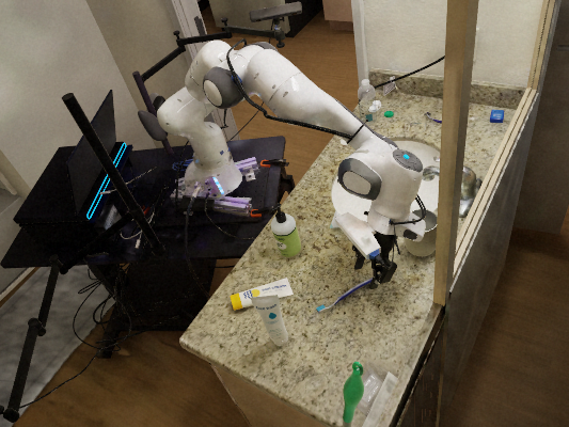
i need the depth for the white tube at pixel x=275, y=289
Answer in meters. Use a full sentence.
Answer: In this image, the depth of the white tube at pixel x=275, y=289 is roughly 1.29 m.
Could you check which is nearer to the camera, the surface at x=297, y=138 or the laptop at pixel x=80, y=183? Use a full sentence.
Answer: Of the laptop at pixel x=80, y=183 and the surface at x=297, y=138, the one nearer the lens is the laptop at pixel x=80, y=183.
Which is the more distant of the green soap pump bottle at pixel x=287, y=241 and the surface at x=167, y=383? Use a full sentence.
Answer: Between the surface at x=167, y=383 and the green soap pump bottle at pixel x=287, y=241, the one that lies farther from the camera is the surface at x=167, y=383.
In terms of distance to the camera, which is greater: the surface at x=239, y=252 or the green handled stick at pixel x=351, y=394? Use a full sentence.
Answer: Between the surface at x=239, y=252 and the green handled stick at pixel x=351, y=394, the object deeper in the scene is the surface at x=239, y=252.
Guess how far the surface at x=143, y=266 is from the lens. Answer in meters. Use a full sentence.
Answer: The surface at x=143, y=266 has a depth from the camera of 2.38 m.
